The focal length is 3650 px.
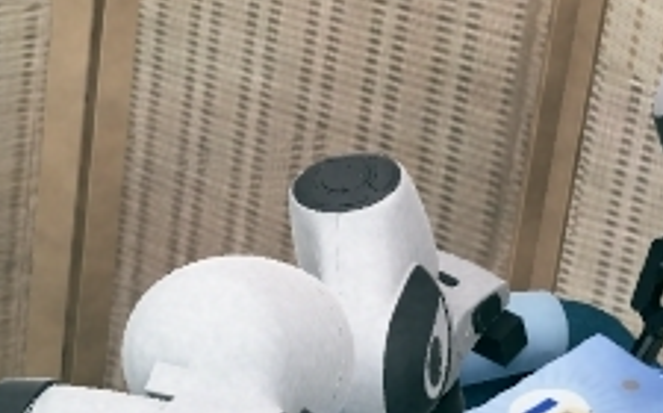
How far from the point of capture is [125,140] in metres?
2.76

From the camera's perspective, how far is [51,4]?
2.68m

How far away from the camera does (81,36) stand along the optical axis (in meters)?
2.69

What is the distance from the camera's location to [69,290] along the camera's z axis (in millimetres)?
2824

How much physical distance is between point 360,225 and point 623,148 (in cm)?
75.5

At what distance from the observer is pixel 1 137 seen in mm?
2752

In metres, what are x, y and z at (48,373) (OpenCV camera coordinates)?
(-0.222, 0.131, 2.864)

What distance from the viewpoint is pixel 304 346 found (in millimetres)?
1933

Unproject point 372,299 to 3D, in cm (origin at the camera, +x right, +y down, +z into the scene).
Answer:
(2.5, 5.7, 222.5)

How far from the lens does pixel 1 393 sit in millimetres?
1879

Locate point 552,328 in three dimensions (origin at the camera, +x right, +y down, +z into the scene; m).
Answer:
(0.168, 0.093, 2.767)

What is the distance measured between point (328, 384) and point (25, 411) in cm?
19.0

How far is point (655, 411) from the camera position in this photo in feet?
8.44

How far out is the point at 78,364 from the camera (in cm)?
286.3

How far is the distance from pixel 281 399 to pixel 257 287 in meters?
0.06
